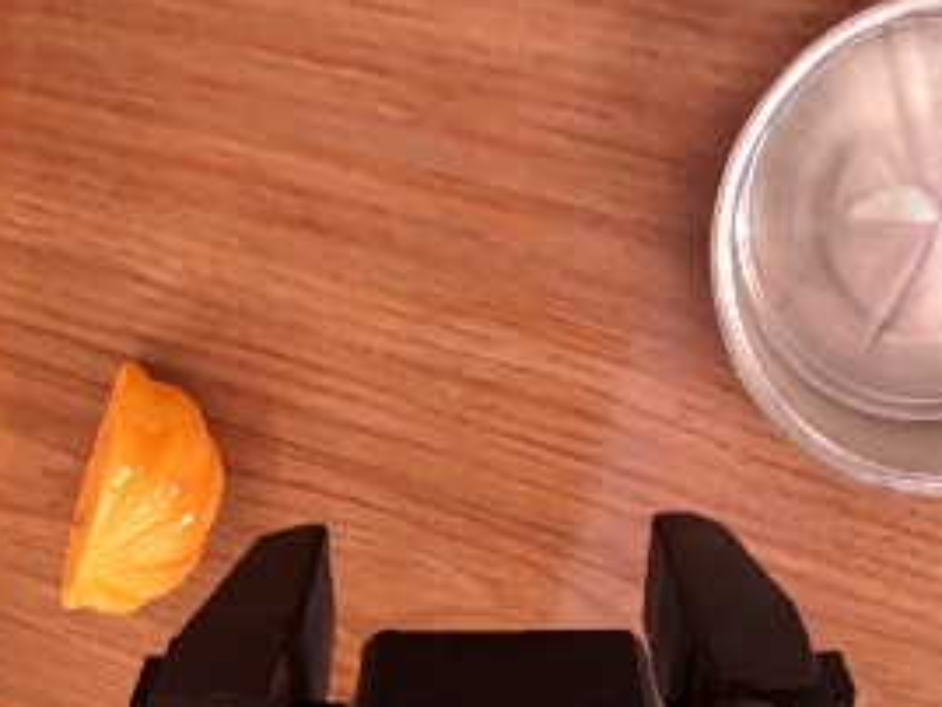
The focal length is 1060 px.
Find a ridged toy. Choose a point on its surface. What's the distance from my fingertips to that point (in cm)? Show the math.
Where the fingertips would meet: pixel (488, 562), depth ≈ 17.6 cm
Ridged toy: pixel (155, 470), depth ≈ 21.5 cm
Forward = object depth - fingertip depth = 21.5 - 17.6 = 3.9 cm
Right of the fingertips ≈ -6.8 cm
Down from the fingertips ≈ -1.3 cm
Straight-line distance = √(forward² + right² + down²) = √(3.9² + (-6.8)² + (-1.3)²) = 7.9 cm
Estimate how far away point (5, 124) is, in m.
0.225
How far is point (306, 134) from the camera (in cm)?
21.6
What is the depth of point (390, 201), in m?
0.219
